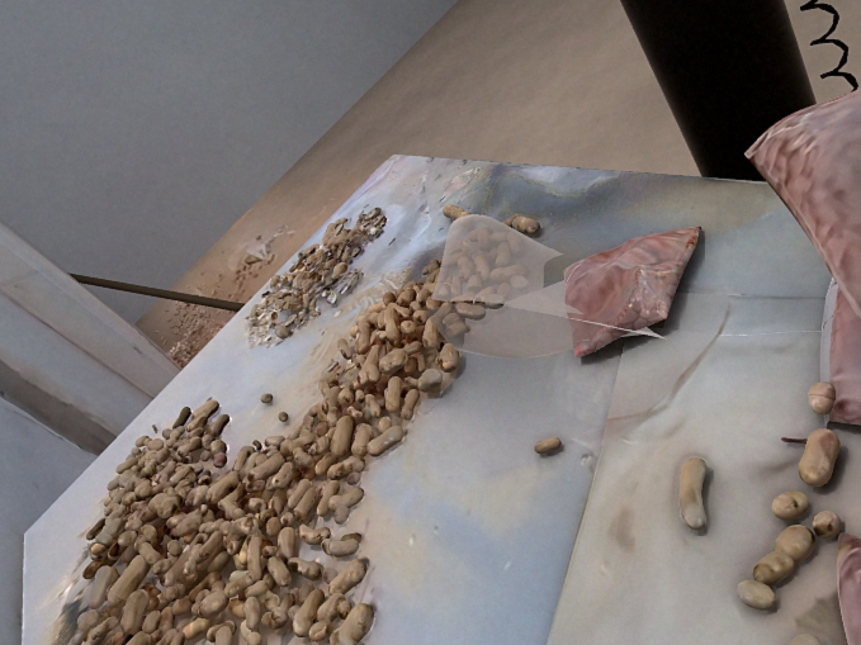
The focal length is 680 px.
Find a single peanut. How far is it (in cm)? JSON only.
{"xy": [692, 470], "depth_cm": 42.9}
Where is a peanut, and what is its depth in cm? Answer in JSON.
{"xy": [826, 450], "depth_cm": 39.1}
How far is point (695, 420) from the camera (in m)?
0.473
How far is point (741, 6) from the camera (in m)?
0.718
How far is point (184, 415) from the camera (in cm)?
90.6
